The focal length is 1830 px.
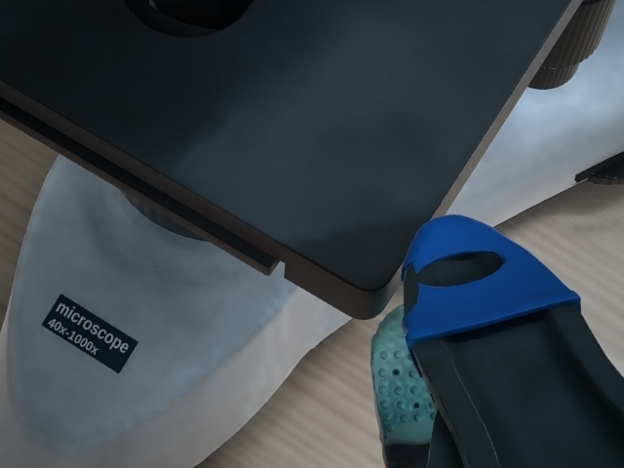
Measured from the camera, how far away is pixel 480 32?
0.38 m

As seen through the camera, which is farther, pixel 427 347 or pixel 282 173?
pixel 282 173

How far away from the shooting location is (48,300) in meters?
0.49

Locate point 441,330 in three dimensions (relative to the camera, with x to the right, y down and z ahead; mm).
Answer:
(22, 17, 318)

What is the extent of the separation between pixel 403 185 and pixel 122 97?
0.193 ft

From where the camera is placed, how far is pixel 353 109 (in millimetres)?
368

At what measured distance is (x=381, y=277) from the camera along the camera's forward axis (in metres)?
0.35

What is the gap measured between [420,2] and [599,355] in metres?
0.10

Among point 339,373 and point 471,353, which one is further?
point 339,373

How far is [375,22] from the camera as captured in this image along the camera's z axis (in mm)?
376

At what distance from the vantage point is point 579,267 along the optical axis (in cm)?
55.9

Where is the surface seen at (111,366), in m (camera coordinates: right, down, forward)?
(-0.053, 0.035, 0.481)

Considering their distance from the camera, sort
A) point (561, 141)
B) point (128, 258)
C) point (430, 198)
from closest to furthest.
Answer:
point (430, 198) → point (128, 258) → point (561, 141)

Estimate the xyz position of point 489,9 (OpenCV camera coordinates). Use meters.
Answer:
(0.037, -0.047, 0.379)

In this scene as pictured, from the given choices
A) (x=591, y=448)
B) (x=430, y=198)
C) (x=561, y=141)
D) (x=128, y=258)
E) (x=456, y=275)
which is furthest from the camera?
(x=561, y=141)

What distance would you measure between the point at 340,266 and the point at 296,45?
0.05 metres

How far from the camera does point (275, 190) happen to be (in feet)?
1.18

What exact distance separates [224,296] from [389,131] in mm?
127

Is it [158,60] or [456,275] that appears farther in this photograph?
[158,60]

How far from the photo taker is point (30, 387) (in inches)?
19.08

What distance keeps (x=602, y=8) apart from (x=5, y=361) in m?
0.18

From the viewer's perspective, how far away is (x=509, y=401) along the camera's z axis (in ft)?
1.02

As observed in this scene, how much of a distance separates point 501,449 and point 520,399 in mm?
11
